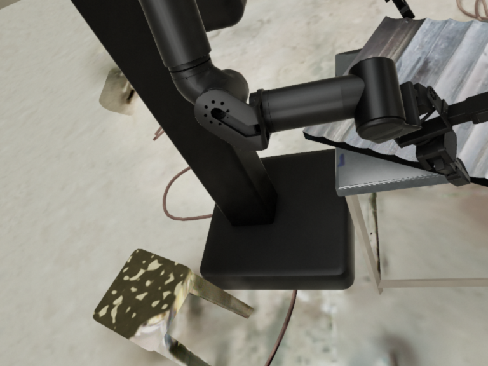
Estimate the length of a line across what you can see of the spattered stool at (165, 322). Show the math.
True size ~ 26.3 cm
Endpoints: (148, 350), (196, 274)
Size in pixels = sqrt((196 - 148)**2 + (350 - 274)**2) = 90 px
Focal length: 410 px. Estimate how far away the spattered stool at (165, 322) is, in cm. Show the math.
Distance = focal length * true size / size in pixels = 410 * 26.3 / 90 = 119.8 cm
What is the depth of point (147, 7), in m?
0.63
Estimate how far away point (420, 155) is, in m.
0.77
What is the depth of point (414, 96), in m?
0.69
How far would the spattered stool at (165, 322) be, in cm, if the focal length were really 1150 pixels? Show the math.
Distance = focal length * true size / size in pixels = 1150 * 26.3 / 90 = 336.1 cm
